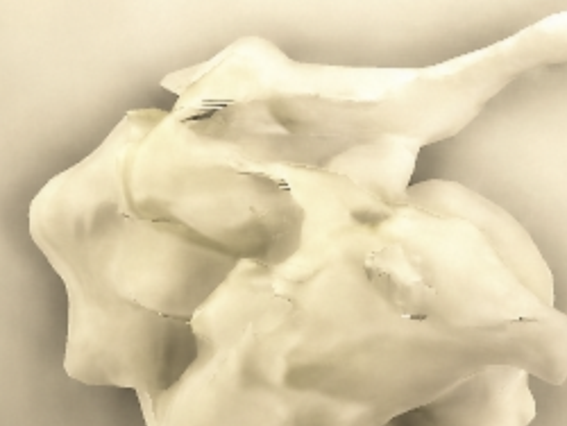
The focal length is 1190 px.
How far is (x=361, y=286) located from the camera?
10.0 cm

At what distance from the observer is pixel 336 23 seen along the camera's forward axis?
0.379 ft

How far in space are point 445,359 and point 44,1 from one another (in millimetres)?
52

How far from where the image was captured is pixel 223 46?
0.118 metres

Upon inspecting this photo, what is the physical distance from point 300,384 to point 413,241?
15mm

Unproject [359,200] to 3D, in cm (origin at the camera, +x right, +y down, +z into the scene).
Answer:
(0.7, -0.1, 10.8)

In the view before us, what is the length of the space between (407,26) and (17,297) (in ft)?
0.170

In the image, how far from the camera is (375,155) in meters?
0.115

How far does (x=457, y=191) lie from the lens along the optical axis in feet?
0.389

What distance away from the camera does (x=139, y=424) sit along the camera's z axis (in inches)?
5.43

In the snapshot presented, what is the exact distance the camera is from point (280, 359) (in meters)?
0.097

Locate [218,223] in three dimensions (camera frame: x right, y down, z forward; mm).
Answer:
(-6, 1, 110)

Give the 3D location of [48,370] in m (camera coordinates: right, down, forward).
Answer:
(-0.026, 0.017, 0.136)

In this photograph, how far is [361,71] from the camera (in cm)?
10.9

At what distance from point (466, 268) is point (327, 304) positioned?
0.040ft

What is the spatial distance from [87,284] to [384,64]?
0.037m

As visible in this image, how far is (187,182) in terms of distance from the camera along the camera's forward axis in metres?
0.107
